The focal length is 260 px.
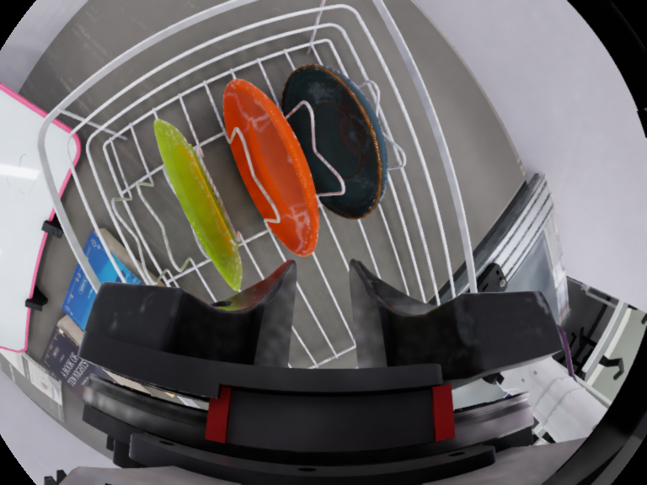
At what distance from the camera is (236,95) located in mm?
173

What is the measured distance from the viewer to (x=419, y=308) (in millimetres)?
71

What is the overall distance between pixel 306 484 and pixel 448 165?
21.8cm

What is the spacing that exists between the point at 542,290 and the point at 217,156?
683mm

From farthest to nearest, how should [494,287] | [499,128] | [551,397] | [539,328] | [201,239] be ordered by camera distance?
[494,287] > [499,128] > [551,397] > [201,239] > [539,328]

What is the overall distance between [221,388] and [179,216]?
0.279m

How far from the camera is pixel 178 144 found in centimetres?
13.1

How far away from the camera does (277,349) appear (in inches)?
3.80

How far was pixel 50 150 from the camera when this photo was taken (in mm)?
155

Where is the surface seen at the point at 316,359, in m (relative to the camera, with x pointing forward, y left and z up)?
(0.345, 0.010, -0.168)

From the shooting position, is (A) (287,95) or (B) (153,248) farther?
(B) (153,248)

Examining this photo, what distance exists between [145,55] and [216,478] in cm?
36.5

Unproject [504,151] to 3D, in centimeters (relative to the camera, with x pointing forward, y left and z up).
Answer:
(33.4, -29.6, 15.0)

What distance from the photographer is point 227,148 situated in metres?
0.253

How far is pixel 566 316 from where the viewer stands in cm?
54.8

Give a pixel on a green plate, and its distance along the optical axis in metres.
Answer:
(189,168), 0.130 metres

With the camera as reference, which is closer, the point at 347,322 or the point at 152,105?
the point at 152,105

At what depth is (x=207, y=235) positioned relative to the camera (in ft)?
0.433

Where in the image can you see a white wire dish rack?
(151, 39)
